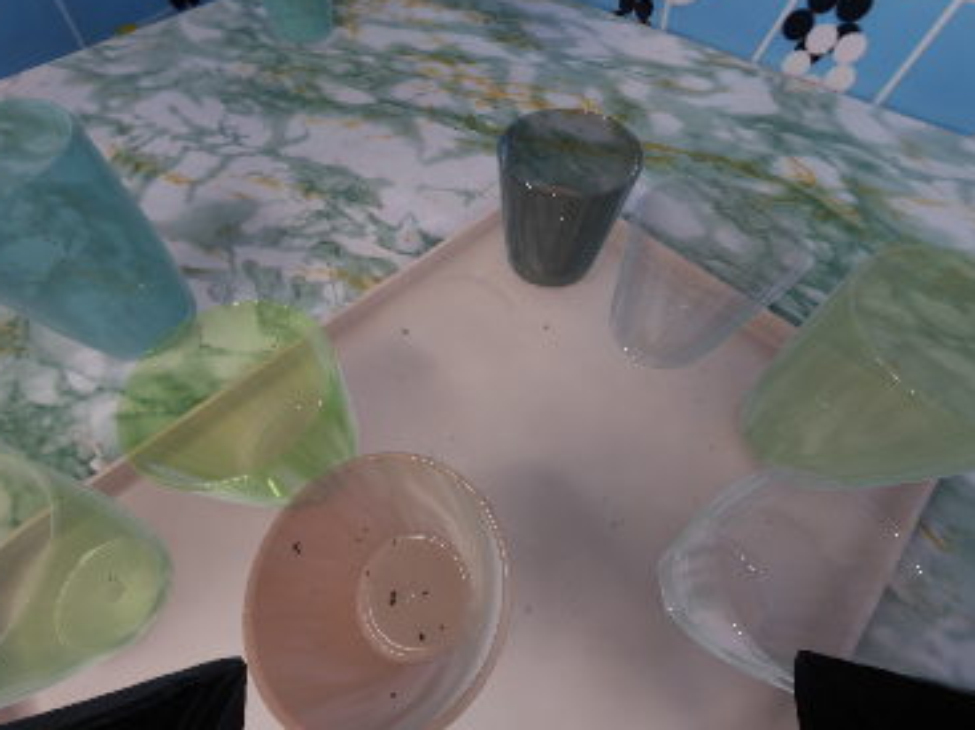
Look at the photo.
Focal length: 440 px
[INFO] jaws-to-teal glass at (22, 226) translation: Left 179 millimetres; up 111 millimetres; forward 88 millimetres.
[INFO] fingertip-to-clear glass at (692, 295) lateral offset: Right 81 millimetres.
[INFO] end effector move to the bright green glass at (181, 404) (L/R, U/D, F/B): Left 126 millimetres; up 44 millimetres; forward 106 millimetres.
